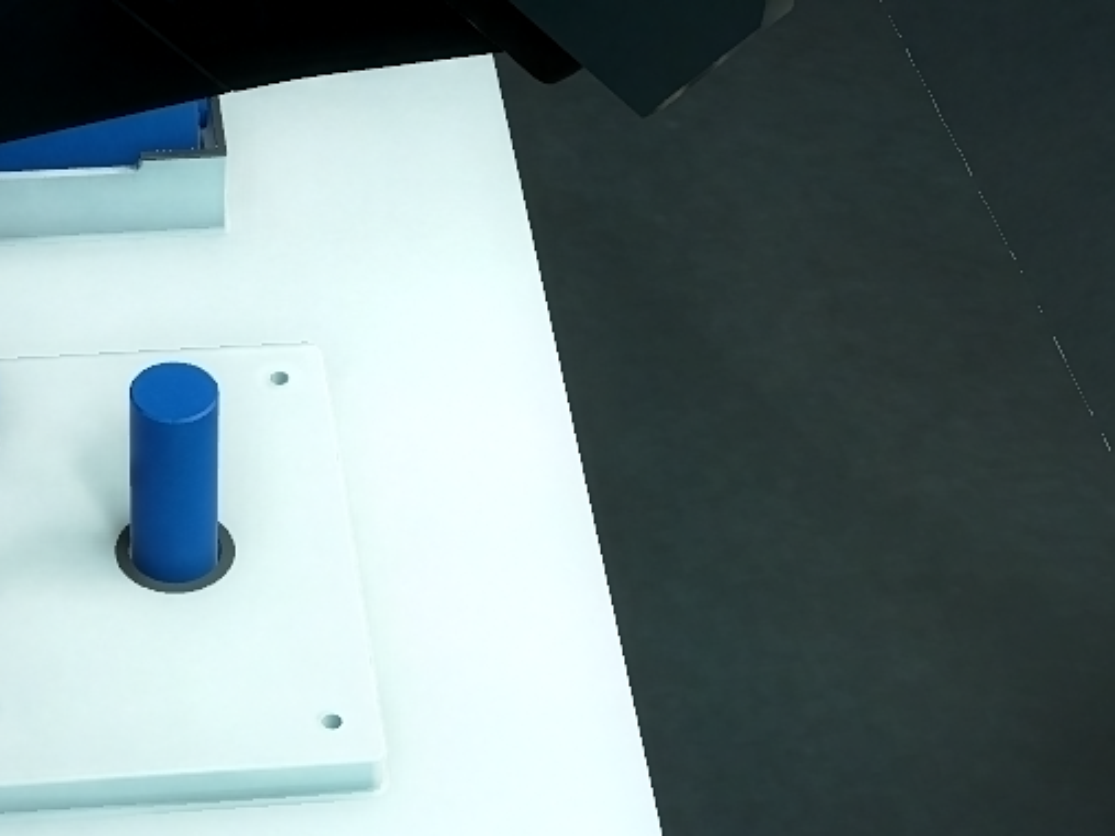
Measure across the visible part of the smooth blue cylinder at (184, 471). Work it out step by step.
Actual size ≈ 1.6 cm
Edge pixels: (130, 471), (217, 471)
Size in pixels = 217 − 130 = 87 px
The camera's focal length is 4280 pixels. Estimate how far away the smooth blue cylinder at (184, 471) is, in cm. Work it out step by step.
Depth = focal length × actual size / size in pixels = 4280 × 1.6 / 87 = 78.7 cm
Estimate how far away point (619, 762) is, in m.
0.774
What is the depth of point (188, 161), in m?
0.856
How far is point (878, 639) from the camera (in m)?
0.807
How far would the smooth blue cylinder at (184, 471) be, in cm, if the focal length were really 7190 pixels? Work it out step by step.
Depth = focal length × actual size / size in pixels = 7190 × 1.6 / 87 = 132.2 cm
